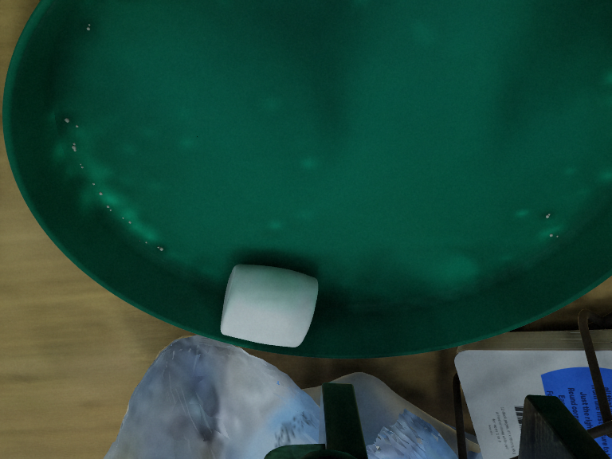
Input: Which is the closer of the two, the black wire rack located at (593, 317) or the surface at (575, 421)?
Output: surface at (575, 421)
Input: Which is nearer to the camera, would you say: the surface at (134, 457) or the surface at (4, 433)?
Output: surface at (134, 457)
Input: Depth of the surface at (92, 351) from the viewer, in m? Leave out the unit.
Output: 0.321
